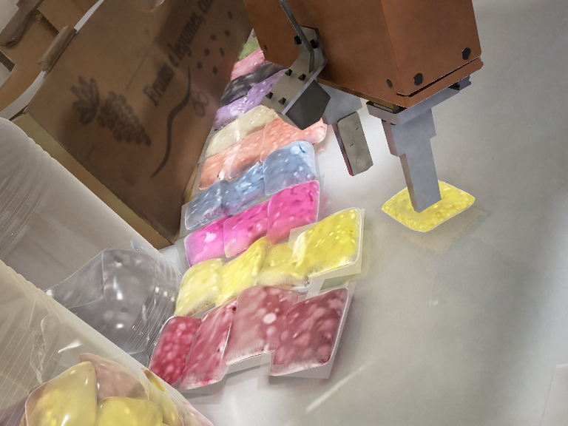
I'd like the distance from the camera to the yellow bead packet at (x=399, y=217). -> 40.8 centimetres.
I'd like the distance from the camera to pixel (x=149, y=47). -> 63.1 centimetres.
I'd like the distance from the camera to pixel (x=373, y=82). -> 30.6 centimetres.
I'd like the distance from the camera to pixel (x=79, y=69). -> 54.9 centimetres.
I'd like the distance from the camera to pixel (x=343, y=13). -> 29.9 centimetres.
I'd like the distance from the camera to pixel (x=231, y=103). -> 67.2 centimetres.
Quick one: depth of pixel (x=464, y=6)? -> 28.5 centimetres.
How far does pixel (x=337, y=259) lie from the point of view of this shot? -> 41.6 centimetres.
